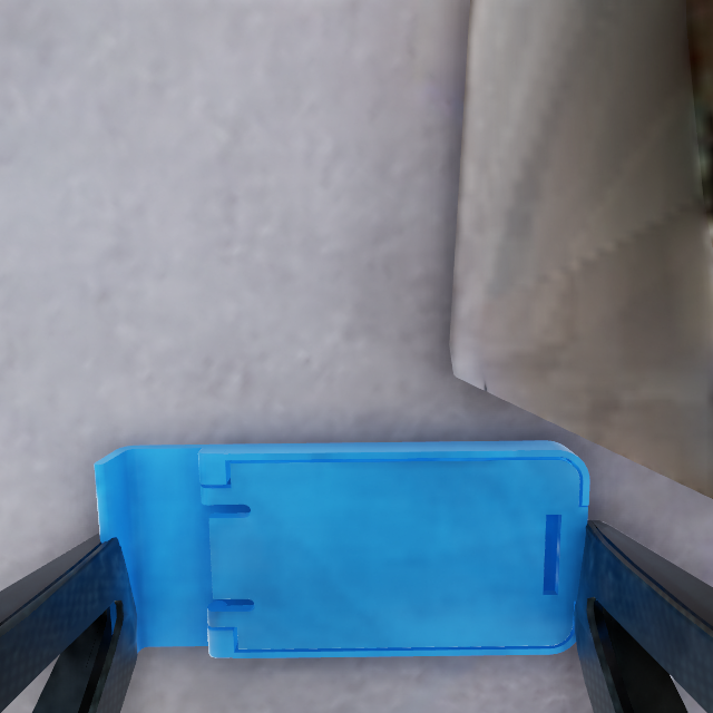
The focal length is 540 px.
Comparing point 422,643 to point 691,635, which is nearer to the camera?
point 691,635

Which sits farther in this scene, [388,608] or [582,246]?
[388,608]

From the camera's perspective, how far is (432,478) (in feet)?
0.292

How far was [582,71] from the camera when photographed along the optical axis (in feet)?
0.110

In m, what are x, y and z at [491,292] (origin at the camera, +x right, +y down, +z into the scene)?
(0.016, -0.007, 0.063)

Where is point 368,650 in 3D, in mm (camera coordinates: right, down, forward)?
(2, 51, 94)

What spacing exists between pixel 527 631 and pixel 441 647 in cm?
1.5

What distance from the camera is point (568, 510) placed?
90 millimetres

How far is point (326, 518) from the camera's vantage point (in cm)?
9.0

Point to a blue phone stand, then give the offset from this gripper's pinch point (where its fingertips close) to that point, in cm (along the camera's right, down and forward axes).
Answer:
[223, 586], offset (-2.1, 0.4, -0.2)

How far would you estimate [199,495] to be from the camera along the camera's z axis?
3.66 inches

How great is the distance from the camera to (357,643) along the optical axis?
0.093 m

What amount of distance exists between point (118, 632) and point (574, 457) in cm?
7.8

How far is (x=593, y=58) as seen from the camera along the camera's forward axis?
0.104ft

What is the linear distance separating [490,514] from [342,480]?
25 millimetres

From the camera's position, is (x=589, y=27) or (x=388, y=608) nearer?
(x=589, y=27)

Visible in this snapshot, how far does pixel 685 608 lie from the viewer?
6.4 centimetres

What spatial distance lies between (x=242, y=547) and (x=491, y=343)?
55 mm
